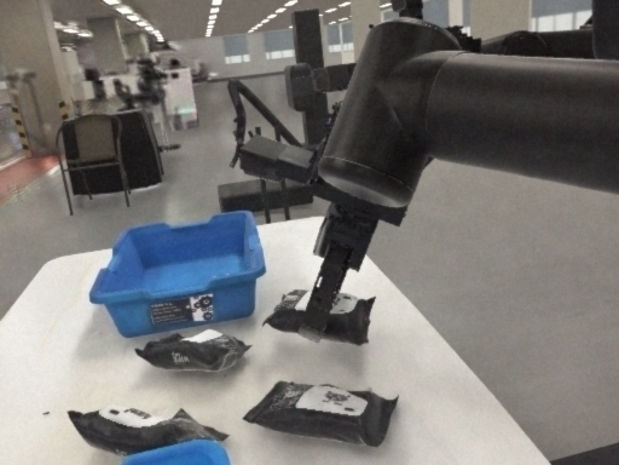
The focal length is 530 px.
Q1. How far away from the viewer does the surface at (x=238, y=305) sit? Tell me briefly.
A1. I'd estimate 739 millimetres.

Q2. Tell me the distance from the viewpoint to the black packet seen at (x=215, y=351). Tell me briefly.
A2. Estimated at 588 millimetres.

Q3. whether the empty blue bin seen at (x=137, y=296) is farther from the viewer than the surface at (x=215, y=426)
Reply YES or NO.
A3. YES

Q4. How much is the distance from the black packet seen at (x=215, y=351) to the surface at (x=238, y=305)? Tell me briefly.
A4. Around 154 millimetres, point to point.

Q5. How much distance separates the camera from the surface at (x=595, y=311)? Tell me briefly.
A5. Roughly 2149 millimetres.

